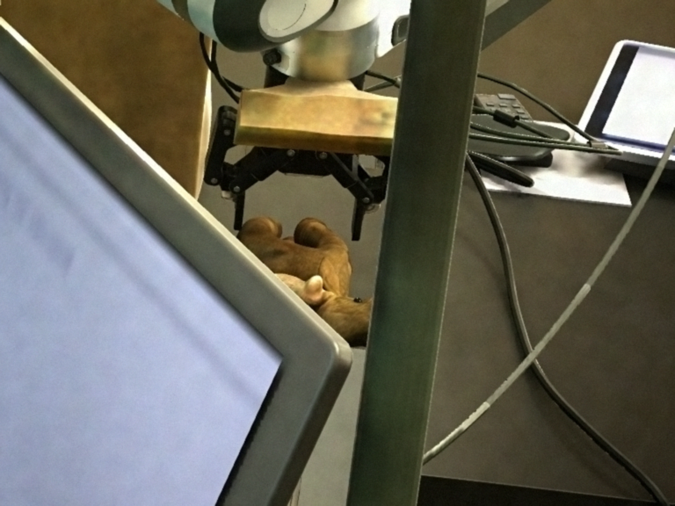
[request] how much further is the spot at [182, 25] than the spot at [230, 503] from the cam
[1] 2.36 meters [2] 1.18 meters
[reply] 2
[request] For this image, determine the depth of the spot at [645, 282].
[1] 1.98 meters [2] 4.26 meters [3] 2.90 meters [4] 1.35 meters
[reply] 1
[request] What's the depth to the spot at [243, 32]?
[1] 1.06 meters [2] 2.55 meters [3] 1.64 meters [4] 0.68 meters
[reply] 3
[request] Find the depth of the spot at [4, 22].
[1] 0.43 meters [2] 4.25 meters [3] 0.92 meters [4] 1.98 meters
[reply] 3
